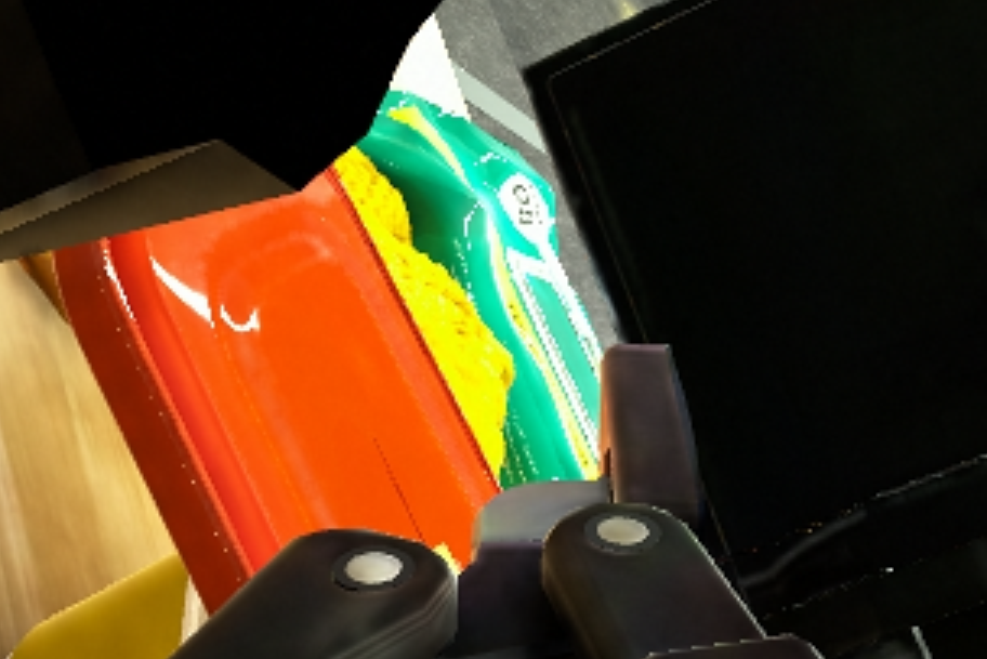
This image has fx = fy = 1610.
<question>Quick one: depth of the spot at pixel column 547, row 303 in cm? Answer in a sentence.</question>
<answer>The depth is 60.6 centimeters.</answer>
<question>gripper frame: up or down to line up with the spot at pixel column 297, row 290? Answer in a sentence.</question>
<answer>To aim directly at the spot at pixel column 297, row 290, the end effector must shift, in its own frame, down.</answer>
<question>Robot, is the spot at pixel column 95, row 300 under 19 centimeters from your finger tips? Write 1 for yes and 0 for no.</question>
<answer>1</answer>
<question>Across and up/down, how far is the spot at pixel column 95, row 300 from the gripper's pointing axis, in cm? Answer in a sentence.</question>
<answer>It's 10.3 centimeters to the left and 1.0 centimeters down.</answer>
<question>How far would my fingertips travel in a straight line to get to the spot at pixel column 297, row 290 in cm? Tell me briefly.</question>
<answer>Around 15.1 centimeters to the spot at pixel column 297, row 290.</answer>
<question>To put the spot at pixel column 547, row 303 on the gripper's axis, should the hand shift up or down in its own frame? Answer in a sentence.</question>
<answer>In the gripper frame, the vertical direction toward the spot at pixel column 547, row 303 is down.</answer>
